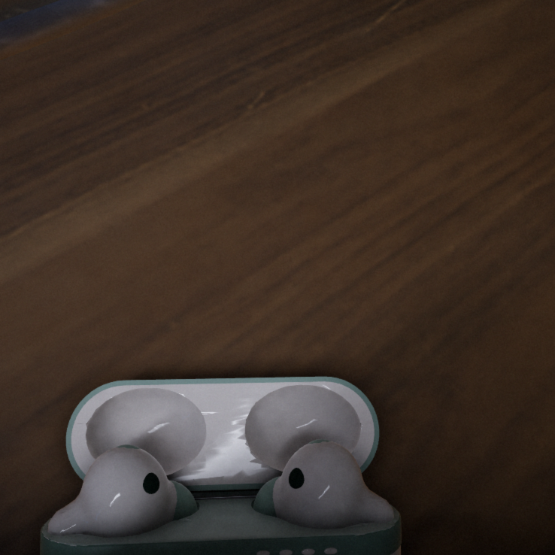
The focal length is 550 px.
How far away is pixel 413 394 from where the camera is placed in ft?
0.42

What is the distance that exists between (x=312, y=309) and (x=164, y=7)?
12.2cm

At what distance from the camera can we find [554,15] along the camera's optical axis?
20.0 cm

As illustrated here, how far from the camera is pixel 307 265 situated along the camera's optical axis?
14.3 cm

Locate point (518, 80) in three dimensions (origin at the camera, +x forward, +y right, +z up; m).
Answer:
(0.182, 0.079, 0.065)

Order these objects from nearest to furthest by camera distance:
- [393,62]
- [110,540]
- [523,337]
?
1. [110,540]
2. [523,337]
3. [393,62]

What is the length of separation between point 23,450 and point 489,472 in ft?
0.33

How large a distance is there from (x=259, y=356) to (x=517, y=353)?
0.205 ft

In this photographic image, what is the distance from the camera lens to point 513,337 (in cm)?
13.7

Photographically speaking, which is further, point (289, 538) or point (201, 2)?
point (201, 2)

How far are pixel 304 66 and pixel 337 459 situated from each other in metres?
0.13

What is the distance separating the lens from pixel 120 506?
0.09 meters

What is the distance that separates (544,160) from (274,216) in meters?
0.08

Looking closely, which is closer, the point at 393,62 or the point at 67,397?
the point at 67,397

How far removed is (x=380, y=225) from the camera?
5.92 inches

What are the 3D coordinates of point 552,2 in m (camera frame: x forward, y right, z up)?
(0.204, 0.101, 0.101)

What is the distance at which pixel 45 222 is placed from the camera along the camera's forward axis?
5.66 inches

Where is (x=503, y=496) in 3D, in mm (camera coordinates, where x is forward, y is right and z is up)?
(119, 48, -47)

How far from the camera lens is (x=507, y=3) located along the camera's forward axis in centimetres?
20.2

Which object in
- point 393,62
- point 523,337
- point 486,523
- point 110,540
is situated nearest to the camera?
point 110,540

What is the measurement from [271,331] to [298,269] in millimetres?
19

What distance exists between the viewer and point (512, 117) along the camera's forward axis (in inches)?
6.84

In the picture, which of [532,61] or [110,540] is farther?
[532,61]
